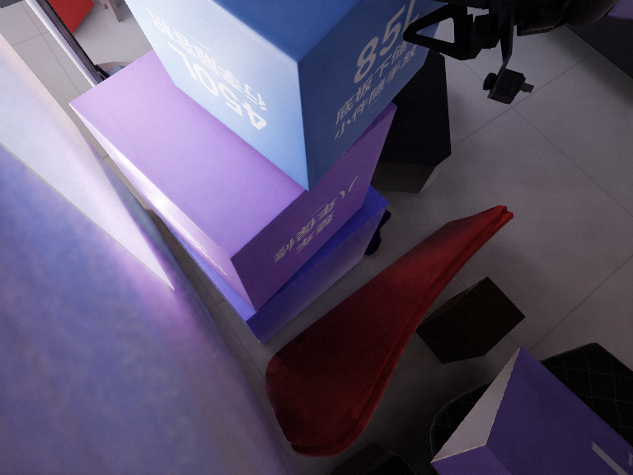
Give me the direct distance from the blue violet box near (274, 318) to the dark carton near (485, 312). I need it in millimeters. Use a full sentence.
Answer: The segment joining the blue violet box near (274, 318) and the dark carton near (485, 312) has a length of 622 millimeters.
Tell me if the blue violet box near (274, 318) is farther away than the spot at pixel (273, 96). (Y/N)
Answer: Y
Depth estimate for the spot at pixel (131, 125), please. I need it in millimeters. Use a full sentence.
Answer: Looking through the camera, the spot at pixel (131, 125) is about 637 millimeters away.
